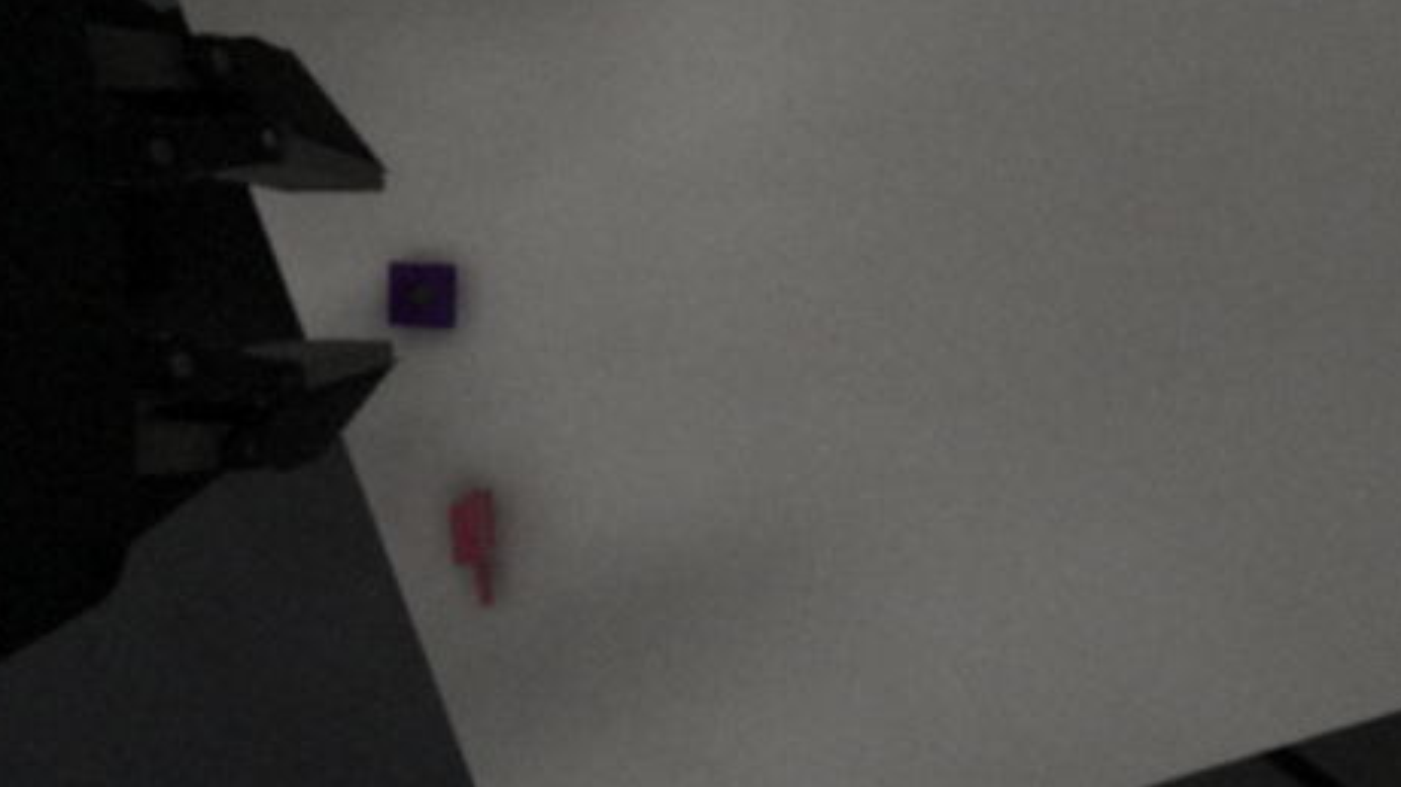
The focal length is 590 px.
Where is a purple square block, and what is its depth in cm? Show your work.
Position in the image: (442, 308)
Opposite edges: (389, 294), (455, 294)
Span in the image = 455 − 389 = 66 px
Physical span ≈ 2.3 cm
Distance = focal length × physical span ÷ span in the image = 590 × 2.3 ÷ 66 = 20.6 cm
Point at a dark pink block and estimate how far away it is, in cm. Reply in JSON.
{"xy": [469, 515], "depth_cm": 19.2}
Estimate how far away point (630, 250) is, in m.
0.204
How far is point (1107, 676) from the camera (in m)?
0.205
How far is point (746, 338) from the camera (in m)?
0.204
